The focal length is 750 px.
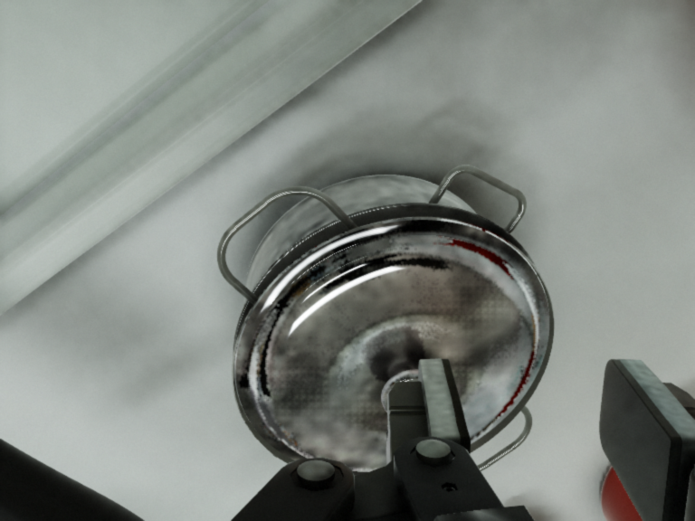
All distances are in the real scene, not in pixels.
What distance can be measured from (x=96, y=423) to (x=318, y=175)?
0.410 feet

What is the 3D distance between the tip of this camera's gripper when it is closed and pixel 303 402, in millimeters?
73

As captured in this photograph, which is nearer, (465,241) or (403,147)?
(465,241)

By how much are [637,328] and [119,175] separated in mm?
211

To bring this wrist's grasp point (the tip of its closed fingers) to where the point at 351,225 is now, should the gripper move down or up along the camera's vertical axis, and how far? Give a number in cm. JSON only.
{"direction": "up", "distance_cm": 4.0}

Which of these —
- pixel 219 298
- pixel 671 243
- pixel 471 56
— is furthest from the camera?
pixel 671 243

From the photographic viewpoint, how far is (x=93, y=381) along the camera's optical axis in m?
0.26

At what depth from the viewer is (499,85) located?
9.29 inches

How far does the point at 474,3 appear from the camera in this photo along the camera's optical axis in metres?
0.22

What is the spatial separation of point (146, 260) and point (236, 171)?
4.3 cm

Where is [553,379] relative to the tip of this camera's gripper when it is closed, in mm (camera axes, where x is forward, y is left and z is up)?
(141, -46, -18)

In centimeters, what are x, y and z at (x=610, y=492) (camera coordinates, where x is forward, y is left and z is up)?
(33.4, -11.7, -10.4)

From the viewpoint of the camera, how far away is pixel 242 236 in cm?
24.6

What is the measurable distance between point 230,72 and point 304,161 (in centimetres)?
4.9

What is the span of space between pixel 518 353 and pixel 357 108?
0.09 meters

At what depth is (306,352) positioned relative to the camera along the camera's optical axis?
207mm

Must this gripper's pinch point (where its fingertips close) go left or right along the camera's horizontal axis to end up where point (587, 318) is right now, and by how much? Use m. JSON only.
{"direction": "right", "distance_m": 0.056}

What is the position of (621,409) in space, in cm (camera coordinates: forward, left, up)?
(15.1, -5.5, -3.0)

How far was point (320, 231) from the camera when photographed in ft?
0.68

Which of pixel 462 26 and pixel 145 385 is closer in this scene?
pixel 462 26

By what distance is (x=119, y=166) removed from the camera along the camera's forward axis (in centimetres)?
19.7

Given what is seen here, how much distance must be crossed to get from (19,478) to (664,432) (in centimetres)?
14.3

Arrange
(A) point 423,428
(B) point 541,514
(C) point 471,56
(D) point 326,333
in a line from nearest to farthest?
(A) point 423,428 → (D) point 326,333 → (C) point 471,56 → (B) point 541,514

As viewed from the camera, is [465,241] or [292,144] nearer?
[465,241]

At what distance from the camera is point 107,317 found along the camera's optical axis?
9.92 inches

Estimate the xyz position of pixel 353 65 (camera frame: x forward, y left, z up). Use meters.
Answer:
(0.224, -0.002, 0.058)

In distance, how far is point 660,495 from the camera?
131 millimetres
